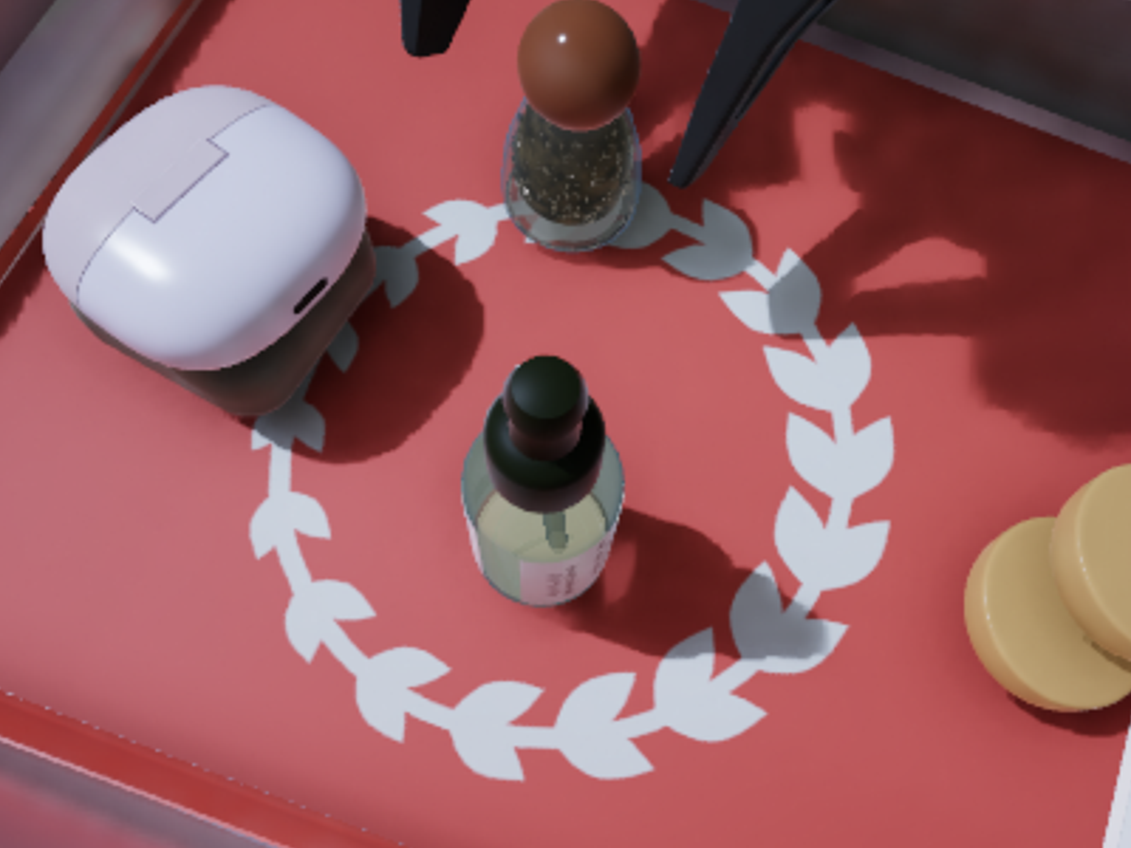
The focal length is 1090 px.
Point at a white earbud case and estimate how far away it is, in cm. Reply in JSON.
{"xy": [247, 204], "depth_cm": 19.2}
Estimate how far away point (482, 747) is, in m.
0.21
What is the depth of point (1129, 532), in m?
0.20
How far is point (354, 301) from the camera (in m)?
0.23
